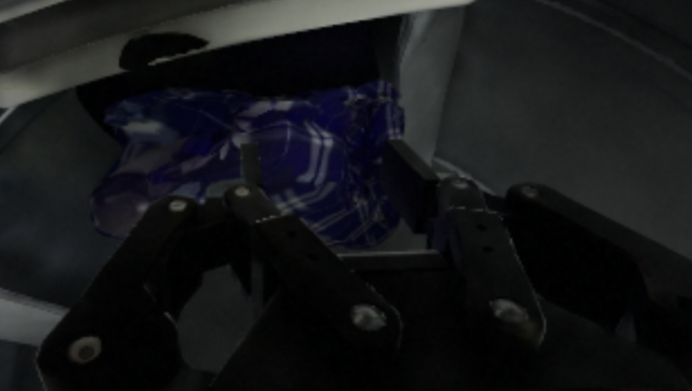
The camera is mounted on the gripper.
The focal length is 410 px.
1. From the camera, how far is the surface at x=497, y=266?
9.4 cm
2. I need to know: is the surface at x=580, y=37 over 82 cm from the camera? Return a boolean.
false
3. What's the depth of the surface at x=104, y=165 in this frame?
49.0 cm
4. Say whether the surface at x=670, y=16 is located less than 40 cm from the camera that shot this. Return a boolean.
true
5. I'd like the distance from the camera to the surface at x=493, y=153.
56.4 cm
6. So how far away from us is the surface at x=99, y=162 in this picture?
48.2 cm
